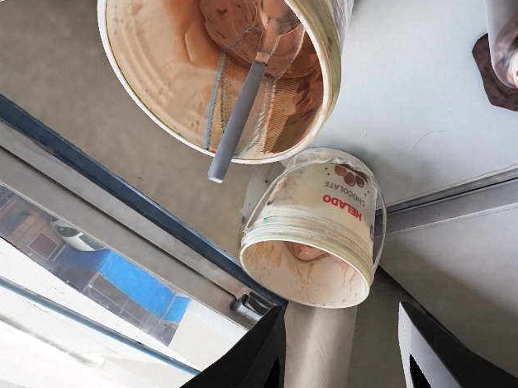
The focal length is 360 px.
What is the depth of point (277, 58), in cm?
41.4
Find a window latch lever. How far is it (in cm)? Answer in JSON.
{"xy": [255, 301], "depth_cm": 55.5}
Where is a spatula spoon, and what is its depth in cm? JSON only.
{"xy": [273, 9], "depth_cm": 36.5}
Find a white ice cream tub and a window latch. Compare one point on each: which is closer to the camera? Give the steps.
White ice cream tub: pixel (332, 227), depth ≈ 47.6 cm
Window latch: pixel (238, 308), depth ≈ 54.2 cm
Depths: 47.6 < 54.2
Answer: white ice cream tub
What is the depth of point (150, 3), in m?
0.331
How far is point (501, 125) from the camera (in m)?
0.477
